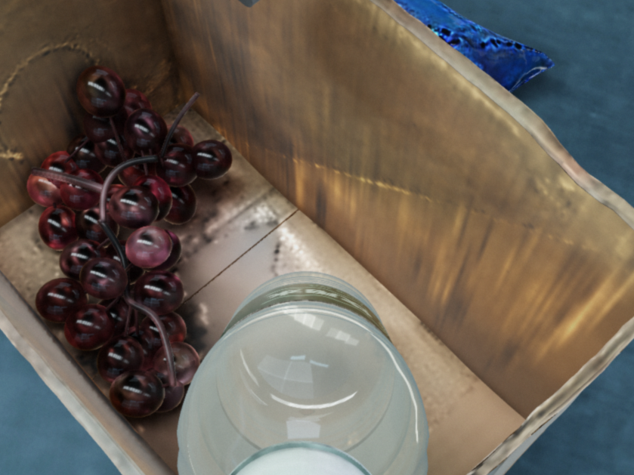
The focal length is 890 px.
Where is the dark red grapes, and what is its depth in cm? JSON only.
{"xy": [149, 189], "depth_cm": 36.3}
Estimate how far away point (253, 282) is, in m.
0.389
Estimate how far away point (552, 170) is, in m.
0.235
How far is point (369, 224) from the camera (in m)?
0.357
